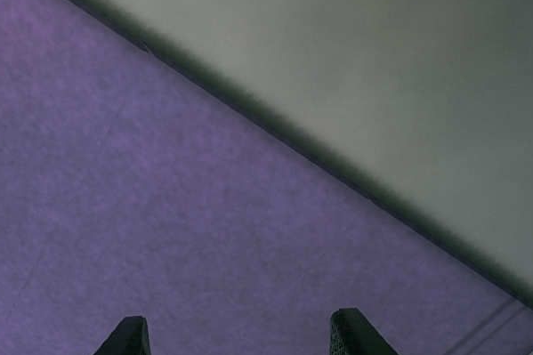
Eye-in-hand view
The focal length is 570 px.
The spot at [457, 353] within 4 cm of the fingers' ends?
no
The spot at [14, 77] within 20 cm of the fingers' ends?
yes
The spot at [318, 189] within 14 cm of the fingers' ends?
yes
